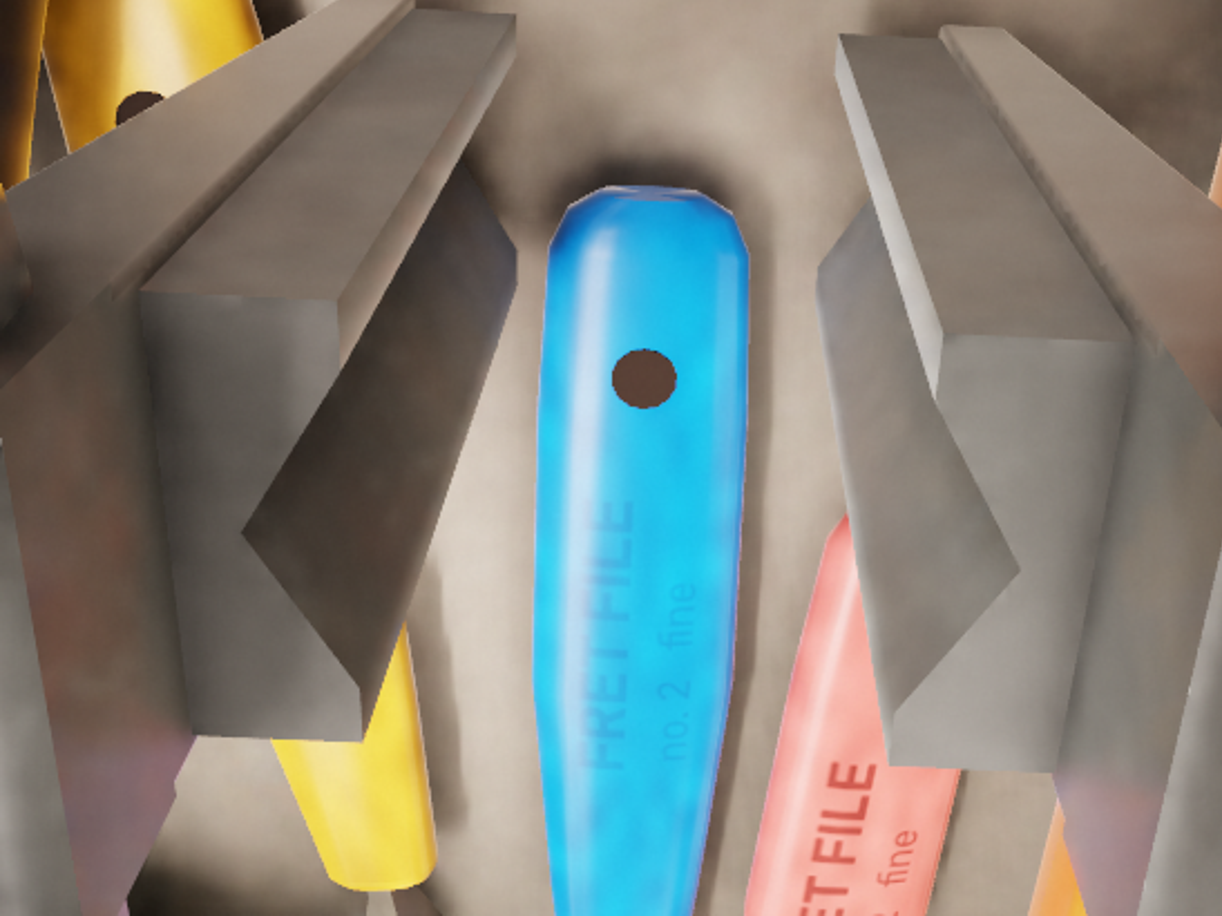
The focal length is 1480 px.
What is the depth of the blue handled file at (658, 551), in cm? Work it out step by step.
Real span ≈ 1.7 cm
Opposite edges: (533, 549), (739, 553)
Span in the image = √((739 − 533)² + (553 − 549)²) = 206 px
Depth = focal length × real span / span in the image = 1480 × 1.7 / 206 = 12.2 cm
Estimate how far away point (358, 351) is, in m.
0.079
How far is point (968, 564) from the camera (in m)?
0.066
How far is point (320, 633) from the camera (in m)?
0.063
